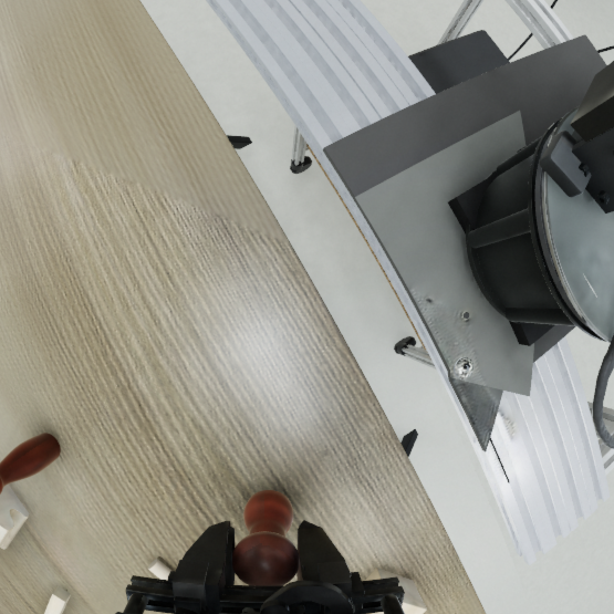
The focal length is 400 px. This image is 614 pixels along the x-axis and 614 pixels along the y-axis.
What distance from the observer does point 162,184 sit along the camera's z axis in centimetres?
19.0

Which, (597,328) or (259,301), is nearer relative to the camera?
(597,328)

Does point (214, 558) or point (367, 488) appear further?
point (367, 488)

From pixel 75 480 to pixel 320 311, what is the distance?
169 millimetres

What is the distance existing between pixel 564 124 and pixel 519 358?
0.420ft

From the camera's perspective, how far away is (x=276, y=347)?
19.6cm

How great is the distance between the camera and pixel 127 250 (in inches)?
7.46

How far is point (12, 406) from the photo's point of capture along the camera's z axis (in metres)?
0.18

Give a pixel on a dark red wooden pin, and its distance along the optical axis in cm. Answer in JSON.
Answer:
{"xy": [34, 454], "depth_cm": 16.2}

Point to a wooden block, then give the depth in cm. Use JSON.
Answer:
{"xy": [1, 518], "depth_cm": 16.2}

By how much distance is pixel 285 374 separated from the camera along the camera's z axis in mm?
196

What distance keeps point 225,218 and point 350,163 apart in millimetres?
69

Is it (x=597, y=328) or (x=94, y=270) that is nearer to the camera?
(x=597, y=328)

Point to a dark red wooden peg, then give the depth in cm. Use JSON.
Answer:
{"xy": [270, 550], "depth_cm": 13.6}

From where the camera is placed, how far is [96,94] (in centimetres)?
18.6

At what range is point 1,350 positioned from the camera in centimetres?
18.4

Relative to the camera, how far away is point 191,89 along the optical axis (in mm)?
191

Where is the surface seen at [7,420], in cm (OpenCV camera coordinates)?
(-17.6, 7.1, 18.5)

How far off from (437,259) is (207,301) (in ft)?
0.38

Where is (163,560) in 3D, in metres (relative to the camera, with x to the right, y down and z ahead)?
(-0.080, 0.151, 0.193)
